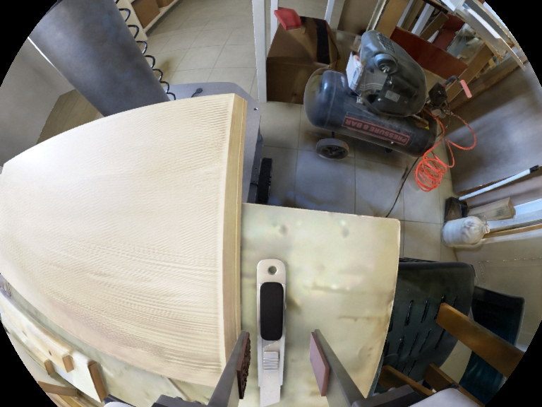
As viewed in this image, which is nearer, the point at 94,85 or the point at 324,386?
the point at 324,386

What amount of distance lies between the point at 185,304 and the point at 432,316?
1.783 ft

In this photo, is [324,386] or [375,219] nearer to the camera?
[324,386]

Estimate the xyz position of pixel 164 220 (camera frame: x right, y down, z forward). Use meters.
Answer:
(-0.088, 0.014, 0.150)

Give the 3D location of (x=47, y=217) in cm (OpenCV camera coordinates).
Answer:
(-29.9, 1.8, 15.2)

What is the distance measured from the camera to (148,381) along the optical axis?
13.0cm

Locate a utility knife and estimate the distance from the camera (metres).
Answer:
(268, 340), 0.137 metres

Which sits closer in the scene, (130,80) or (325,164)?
(130,80)

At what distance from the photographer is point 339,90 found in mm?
694

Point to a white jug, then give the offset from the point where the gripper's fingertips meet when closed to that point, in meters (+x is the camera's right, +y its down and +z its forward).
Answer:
(472,233), offset (1.031, 0.049, 0.544)

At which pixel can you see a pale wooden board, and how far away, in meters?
(149, 261), 0.143 meters

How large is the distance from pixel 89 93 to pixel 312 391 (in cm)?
54.8

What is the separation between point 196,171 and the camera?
159mm

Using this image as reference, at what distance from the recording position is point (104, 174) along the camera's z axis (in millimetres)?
160

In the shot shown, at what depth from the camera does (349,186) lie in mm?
985

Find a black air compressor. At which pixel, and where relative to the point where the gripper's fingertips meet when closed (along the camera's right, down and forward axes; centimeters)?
(332, 97), offset (23.8, -52.8, 58.1)

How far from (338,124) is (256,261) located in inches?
31.36

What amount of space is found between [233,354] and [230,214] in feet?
0.331

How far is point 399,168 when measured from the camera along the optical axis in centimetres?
101.4

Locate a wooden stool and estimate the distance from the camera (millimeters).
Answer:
(458, 323), 252 millimeters

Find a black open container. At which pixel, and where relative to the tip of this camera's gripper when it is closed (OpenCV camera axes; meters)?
[456, 210], offset (1.235, -0.061, 0.829)

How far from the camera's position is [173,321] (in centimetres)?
13.3

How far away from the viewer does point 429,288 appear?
0.340m
